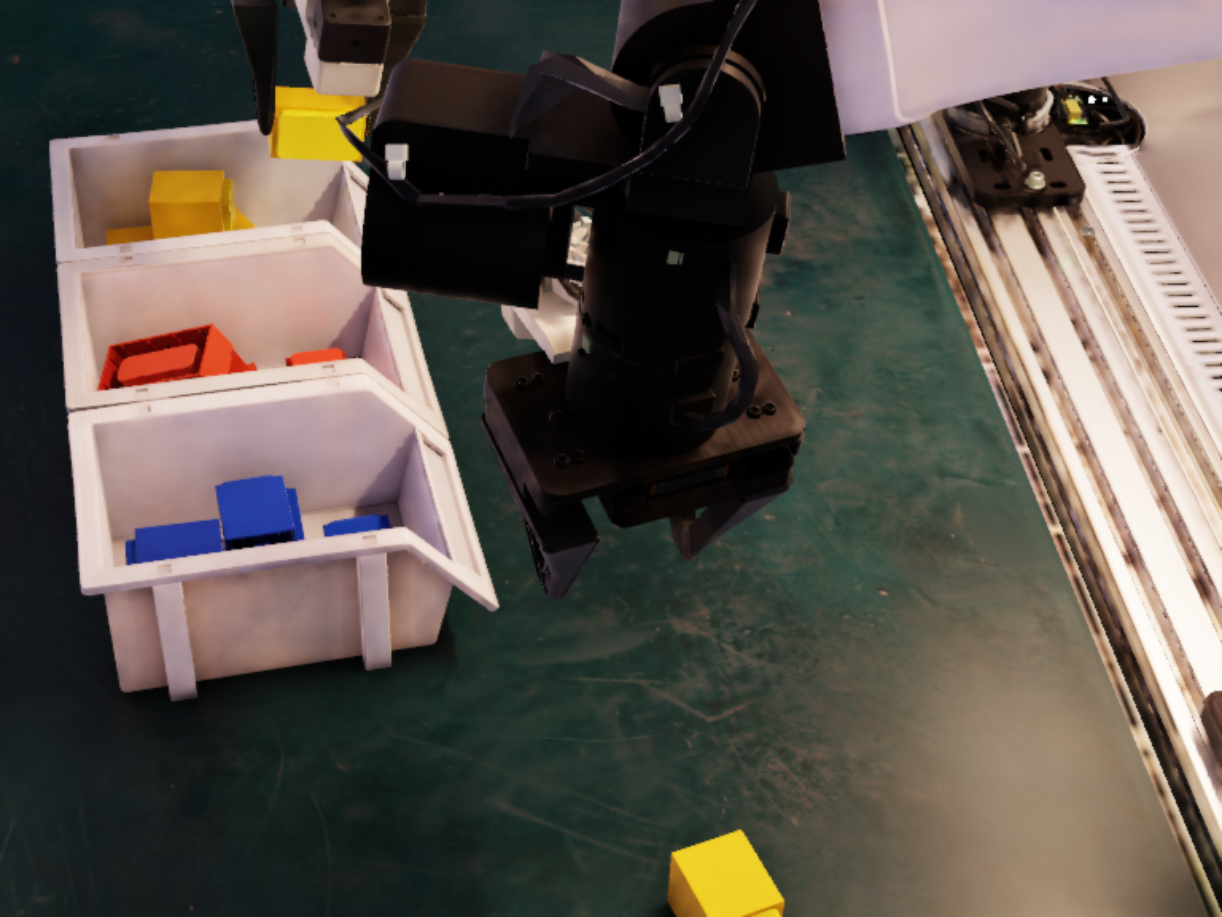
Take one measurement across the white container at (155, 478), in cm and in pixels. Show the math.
True size ≈ 13.4 cm
Opposite edges: (256, 387), (300, 665)
Size in the image = √((300 − 256)² + (665 − 387)²) = 281 px
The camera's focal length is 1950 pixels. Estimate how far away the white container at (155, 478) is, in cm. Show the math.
Depth = focal length × true size / size in the image = 1950 × 13.4 / 281 = 93.0 cm
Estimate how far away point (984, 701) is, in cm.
90.0
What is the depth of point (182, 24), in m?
1.350
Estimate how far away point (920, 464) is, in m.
1.025
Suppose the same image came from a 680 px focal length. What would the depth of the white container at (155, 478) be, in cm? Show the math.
Depth = focal length × true size / size in the image = 680 × 13.4 / 281 = 32.4 cm
